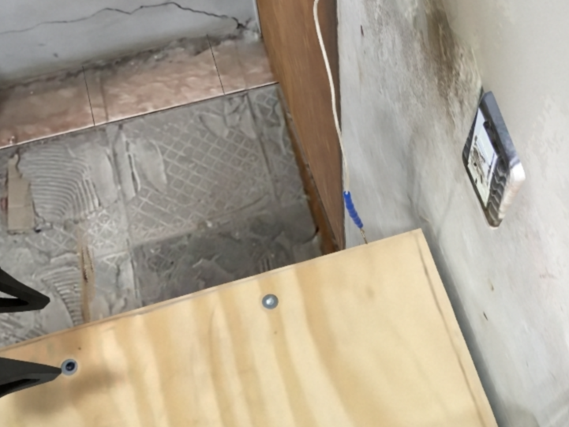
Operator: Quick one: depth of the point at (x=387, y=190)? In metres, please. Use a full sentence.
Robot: The distance from the camera to the point at (x=387, y=190) is 1.17 m.
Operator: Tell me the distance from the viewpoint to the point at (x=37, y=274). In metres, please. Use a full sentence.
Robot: In this image, the depth of the point at (x=37, y=274) is roughly 2.06 m.
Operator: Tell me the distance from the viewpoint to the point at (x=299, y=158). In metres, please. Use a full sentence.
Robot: Judging by eye, the point at (x=299, y=158) is 2.14 m from the camera.
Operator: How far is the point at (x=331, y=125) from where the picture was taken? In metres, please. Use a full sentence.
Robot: Along the camera's viewing axis, the point at (x=331, y=125) is 1.58 m out.
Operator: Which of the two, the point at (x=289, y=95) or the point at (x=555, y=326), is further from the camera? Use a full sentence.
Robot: Of the point at (x=289, y=95) and the point at (x=555, y=326), the more distant from the viewpoint is the point at (x=289, y=95).
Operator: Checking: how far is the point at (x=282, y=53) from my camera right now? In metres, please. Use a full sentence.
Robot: The estimated depth of the point at (x=282, y=53) from the camera is 1.97 m.
